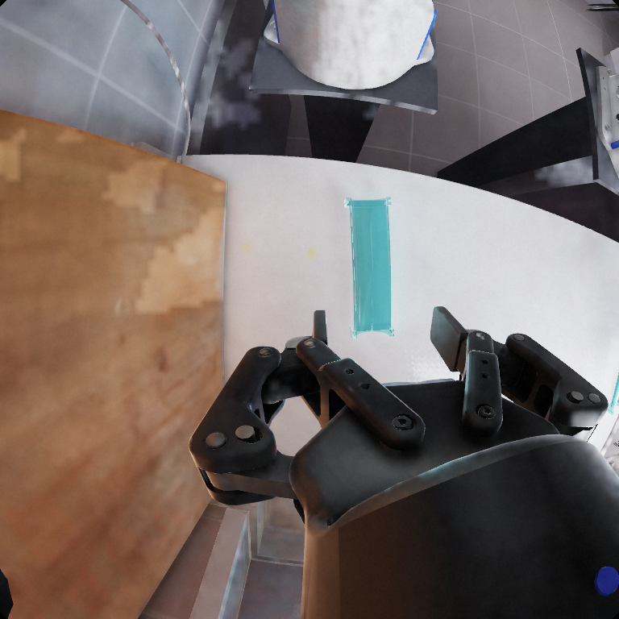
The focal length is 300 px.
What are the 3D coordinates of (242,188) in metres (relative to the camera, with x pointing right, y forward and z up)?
(-0.070, 0.287, 0.126)

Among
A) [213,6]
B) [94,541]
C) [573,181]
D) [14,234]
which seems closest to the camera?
[14,234]

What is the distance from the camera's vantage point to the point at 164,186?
184mm

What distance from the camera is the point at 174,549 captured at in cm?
20.9

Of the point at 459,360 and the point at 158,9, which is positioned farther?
the point at 158,9

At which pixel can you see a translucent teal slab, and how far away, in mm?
(372, 236), 287 mm

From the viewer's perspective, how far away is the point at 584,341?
305mm

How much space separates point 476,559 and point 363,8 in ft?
0.882

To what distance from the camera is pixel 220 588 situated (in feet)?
0.638

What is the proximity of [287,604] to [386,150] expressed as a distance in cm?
128.2

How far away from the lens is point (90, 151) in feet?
0.369

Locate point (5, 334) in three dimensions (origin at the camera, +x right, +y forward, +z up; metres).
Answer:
(-0.130, 0.080, -0.011)

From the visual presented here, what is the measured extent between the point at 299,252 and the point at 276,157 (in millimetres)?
103

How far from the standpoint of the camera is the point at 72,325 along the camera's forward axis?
121 millimetres

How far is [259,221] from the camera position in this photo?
0.294 metres

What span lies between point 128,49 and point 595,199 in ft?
2.881

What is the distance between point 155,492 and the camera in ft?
0.636

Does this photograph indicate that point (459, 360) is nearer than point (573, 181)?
Yes
